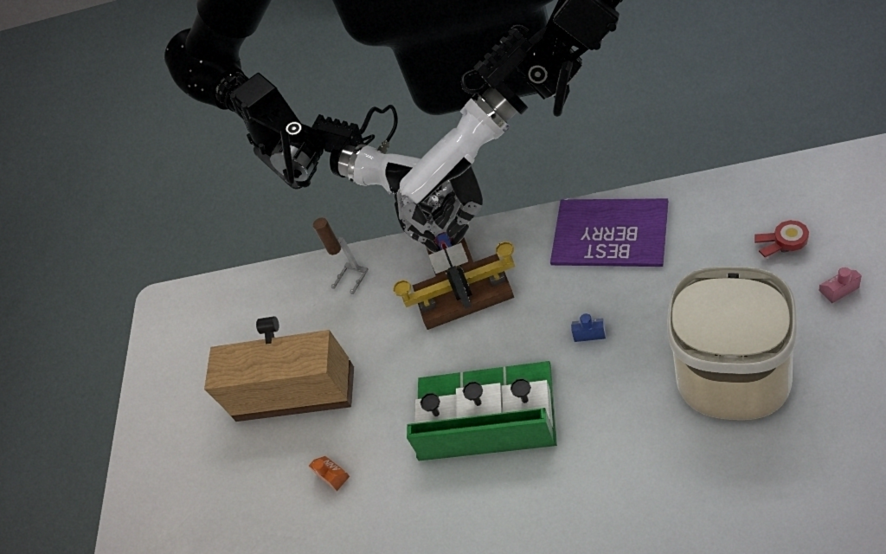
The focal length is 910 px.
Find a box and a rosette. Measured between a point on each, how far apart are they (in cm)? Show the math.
Box: at (240, 379), depth ≈ 114.4 cm
Rosette: at (793, 233), depth ≈ 114.9 cm
Difference in the image plane ≈ 72.1 cm
Depth difference = 114.9 − 114.4 = 0.5 cm
Total distance = √(difference in the image plane² + depth difference²) = √(72.1² + 0.5²) = 72.1 cm
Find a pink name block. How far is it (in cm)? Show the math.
Position in the image: (847, 279)
Edges: (825, 297), (857, 271)
Size in pixels = √((857 − 825)² + (297 − 271)²) = 41 px
Real size ≈ 4.8 cm
Depth = focal length × real size ÷ size in pixels = 910 × 4.8 ÷ 41 = 106.5 cm
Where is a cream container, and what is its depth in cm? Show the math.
Position in the image: (719, 366)
Edges: (731, 266), (731, 419)
Size in pixels = 419 − 266 = 153 px
Real size ≈ 17.5 cm
Depth = focal length × real size ÷ size in pixels = 910 × 17.5 ÷ 153 = 104.1 cm
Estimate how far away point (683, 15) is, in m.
2.509
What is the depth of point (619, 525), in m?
1.011
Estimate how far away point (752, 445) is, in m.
1.026
